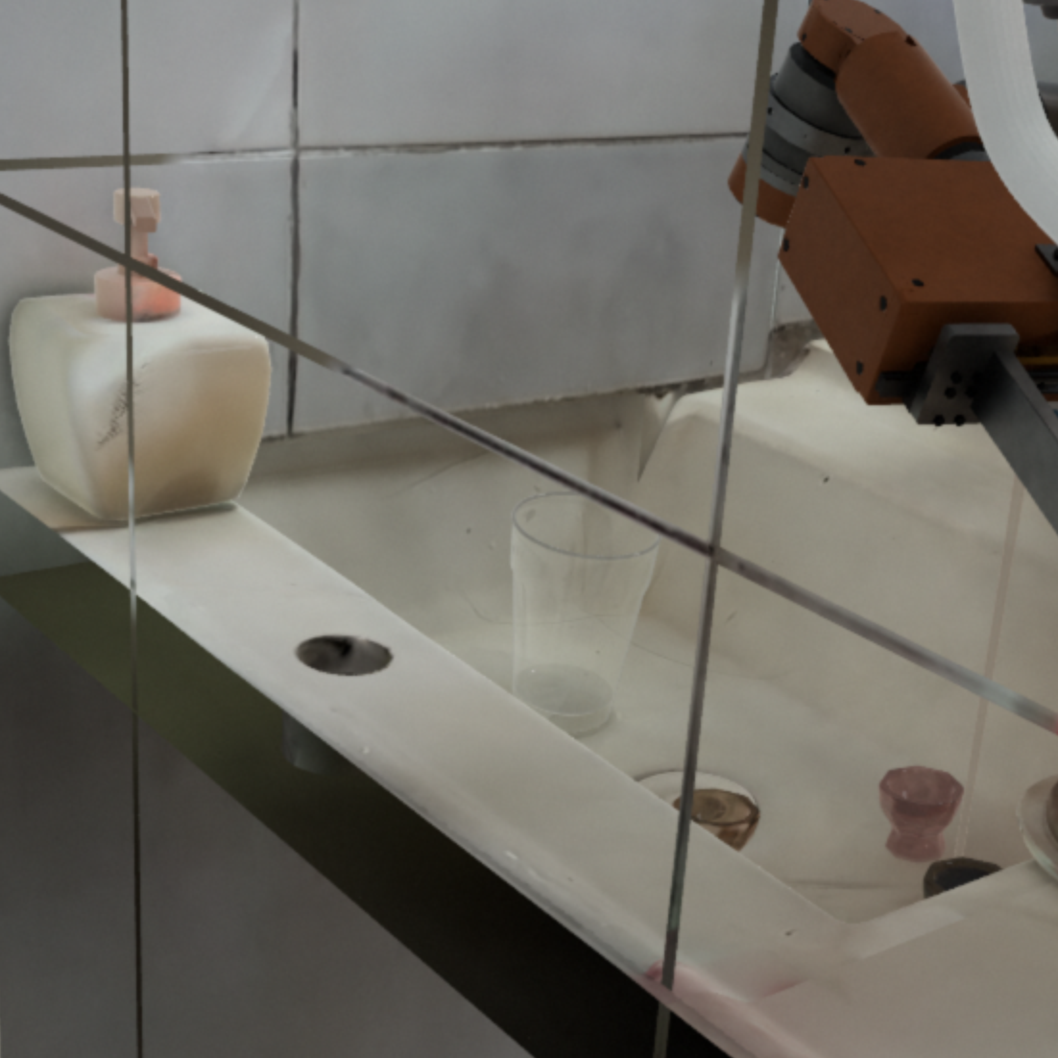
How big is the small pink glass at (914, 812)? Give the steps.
Real size ≈ 4.0 cm
Edges: (904, 856), (926, 768)
Apparent size = √((926 - 904)² + (856 - 768)²) = 91 px
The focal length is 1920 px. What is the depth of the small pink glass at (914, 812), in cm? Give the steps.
Depth = focal length · real size / apparent size = 1920 · 4.0 / 91 = 84.4 cm
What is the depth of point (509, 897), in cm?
63.2
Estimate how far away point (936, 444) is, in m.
1.018
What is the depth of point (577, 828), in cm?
59.9
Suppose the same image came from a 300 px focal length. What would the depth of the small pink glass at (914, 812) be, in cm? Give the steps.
Depth = focal length · real size / apparent size = 300 · 4.0 / 91 = 13.2 cm
